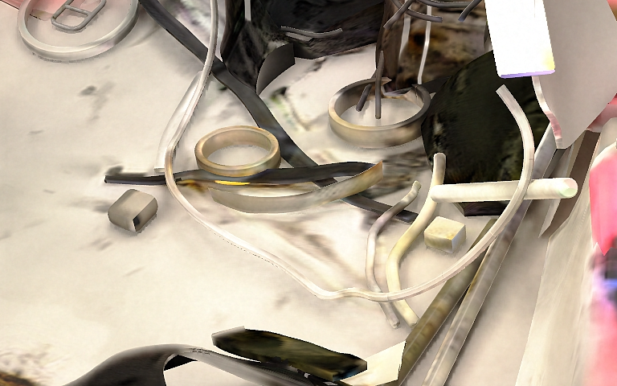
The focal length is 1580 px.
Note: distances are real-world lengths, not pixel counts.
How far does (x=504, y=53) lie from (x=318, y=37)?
28.6 centimetres

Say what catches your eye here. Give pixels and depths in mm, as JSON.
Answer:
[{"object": "cream bent strip", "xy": [394, 257], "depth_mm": 781}, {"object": "small grey block", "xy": [130, 209], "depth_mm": 828}, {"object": "long thin rod", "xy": [478, 287], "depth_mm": 749}, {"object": "white cord", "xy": [169, 175], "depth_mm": 835}]

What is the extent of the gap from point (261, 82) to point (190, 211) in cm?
12.8

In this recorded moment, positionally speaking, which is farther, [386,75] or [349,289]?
[386,75]

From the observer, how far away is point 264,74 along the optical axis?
2.987ft

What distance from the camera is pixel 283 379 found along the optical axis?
0.659m

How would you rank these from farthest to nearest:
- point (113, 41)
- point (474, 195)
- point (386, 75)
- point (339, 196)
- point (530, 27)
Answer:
point (113, 41) > point (386, 75) > point (339, 196) > point (474, 195) > point (530, 27)

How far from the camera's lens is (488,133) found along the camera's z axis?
82.8 cm

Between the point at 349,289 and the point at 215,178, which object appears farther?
the point at 215,178

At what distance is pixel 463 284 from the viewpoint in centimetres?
75.9

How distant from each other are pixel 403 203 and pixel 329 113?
0.085 meters

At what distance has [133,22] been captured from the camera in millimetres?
982

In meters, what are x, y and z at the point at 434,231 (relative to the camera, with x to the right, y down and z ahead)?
(0.063, 0.019, 0.788)

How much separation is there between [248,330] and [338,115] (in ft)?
0.806

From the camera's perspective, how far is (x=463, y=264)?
0.692 meters

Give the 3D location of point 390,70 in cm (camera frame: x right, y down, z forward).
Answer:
(4.6, -6.9, 88.7)

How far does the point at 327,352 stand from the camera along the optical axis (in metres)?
0.645

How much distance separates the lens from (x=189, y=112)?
35.44 inches
